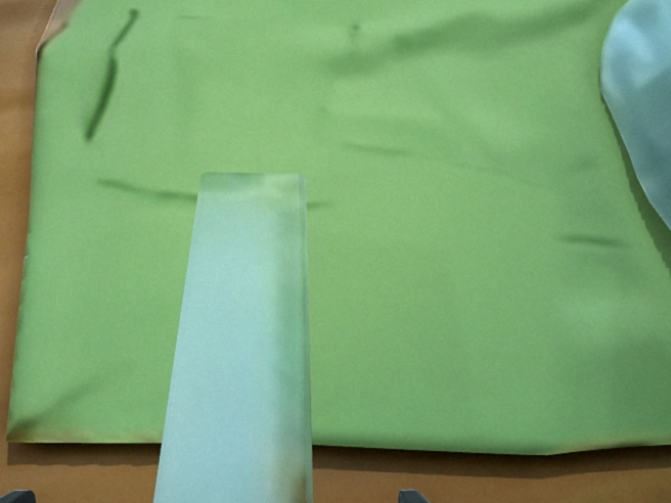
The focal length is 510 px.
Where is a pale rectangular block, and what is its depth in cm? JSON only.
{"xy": [218, 458], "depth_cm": 10.2}
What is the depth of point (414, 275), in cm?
15.5
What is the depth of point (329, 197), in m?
0.171
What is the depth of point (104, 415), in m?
0.132
